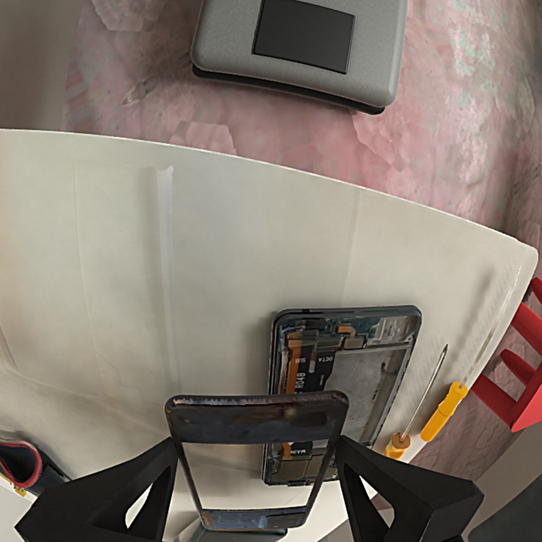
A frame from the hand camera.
Q: If the end effector should aim straight at the yellow handled screwdriver at x=393, y=448, what in-plane move is needed? No need to be exact. Answer in a sentence.
A: Adjust 0.09 m right and 0.04 m down.
Q: Along the approach axis, how far is the yellow handled screwdriver at x=393, y=448 ahead of the jaws? No need to be exact. Tell me briefly.
A: Approximately 0.03 m.
